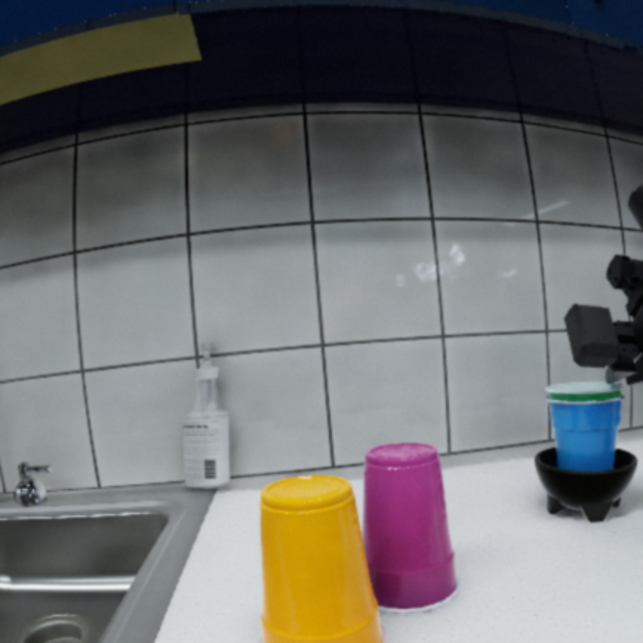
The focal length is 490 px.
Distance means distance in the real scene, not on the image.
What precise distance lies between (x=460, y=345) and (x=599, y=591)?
1.745 feet

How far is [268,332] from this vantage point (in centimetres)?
77.8

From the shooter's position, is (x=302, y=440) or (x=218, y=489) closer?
(x=218, y=489)

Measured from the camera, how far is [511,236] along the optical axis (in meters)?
0.820

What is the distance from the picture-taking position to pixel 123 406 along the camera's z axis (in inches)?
29.60

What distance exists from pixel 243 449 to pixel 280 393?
0.361 feet

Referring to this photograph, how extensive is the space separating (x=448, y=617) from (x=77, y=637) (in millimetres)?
526

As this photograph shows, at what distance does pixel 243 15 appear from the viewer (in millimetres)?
533

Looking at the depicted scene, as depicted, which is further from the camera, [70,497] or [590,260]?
[590,260]

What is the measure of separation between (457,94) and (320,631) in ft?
2.692

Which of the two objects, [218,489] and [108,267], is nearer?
[218,489]

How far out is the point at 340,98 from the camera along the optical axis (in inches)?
31.13

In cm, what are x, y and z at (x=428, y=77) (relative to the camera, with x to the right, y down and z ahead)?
(16.6, -40.2, 72.0)

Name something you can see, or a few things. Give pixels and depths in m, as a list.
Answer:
- purple cup [414, 581]: 0.321 m

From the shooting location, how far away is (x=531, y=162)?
0.831 m

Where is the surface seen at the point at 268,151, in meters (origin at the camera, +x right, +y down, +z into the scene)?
(-0.089, -0.288, 0.793)

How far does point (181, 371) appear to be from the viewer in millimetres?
763

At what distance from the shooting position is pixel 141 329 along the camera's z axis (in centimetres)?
76.1
